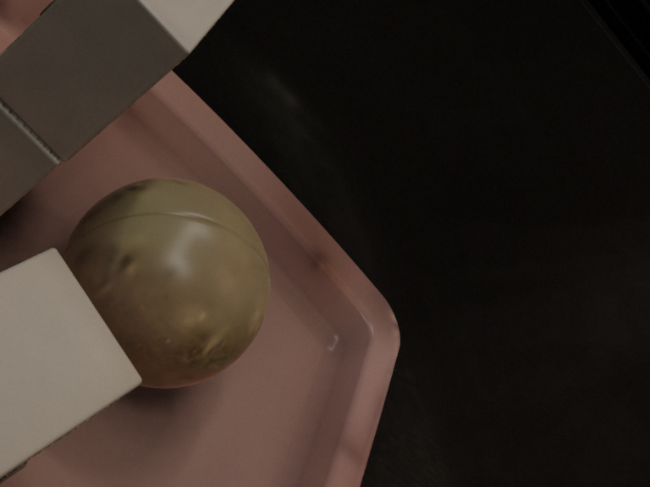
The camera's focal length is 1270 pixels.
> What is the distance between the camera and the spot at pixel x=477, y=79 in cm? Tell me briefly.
The spot at pixel x=477, y=79 sits about 47.4 cm away.
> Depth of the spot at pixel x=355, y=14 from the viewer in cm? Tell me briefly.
42.7 cm, roughly.
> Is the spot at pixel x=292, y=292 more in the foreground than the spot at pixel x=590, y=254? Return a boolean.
true
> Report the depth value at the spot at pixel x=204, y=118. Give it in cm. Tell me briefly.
Its depth is about 31.2 cm.
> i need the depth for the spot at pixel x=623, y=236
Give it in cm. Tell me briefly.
It's 50.5 cm away.
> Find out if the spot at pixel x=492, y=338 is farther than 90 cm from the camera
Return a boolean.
false
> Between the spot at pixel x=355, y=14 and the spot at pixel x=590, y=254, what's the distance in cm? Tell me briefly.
My estimate is 12.9 cm.
